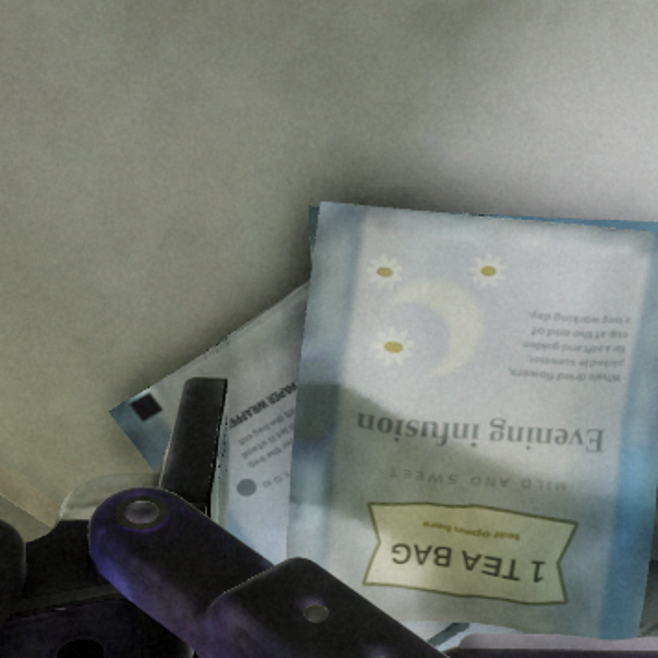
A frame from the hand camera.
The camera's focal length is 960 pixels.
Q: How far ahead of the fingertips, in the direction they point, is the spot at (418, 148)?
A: Approximately 1.4 cm.
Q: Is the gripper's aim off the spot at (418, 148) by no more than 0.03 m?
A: No.
